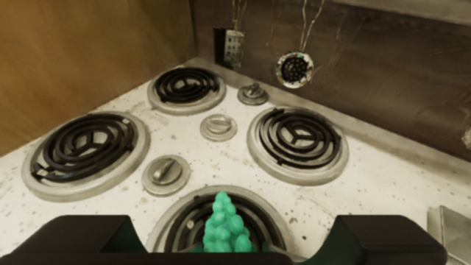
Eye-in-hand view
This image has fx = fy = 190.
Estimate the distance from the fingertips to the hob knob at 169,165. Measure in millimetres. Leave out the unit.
109
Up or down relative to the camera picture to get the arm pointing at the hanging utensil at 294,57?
up
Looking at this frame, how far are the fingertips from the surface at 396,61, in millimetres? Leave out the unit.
276
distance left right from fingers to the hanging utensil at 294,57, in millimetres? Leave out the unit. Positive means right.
80
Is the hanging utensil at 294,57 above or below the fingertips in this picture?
above
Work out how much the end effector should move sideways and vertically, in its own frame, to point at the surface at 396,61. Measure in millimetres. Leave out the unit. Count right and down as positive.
(199, -136)
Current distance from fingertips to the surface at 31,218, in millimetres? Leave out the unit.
200
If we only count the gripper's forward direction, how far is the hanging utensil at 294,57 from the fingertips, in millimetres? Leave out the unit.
150
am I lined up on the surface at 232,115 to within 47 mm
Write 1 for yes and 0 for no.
0
